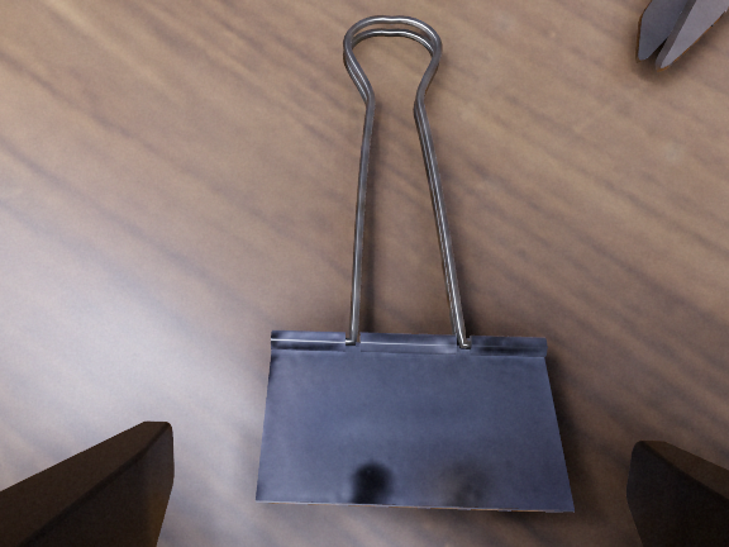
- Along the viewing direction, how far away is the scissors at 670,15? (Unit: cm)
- 14.9 centimeters
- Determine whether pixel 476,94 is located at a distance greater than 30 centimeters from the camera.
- no
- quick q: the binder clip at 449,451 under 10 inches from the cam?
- yes
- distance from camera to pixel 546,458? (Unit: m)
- 0.117 meters
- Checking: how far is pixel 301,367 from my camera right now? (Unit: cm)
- 12.7 centimeters
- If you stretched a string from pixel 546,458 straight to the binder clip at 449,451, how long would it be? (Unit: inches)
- 0.6 inches
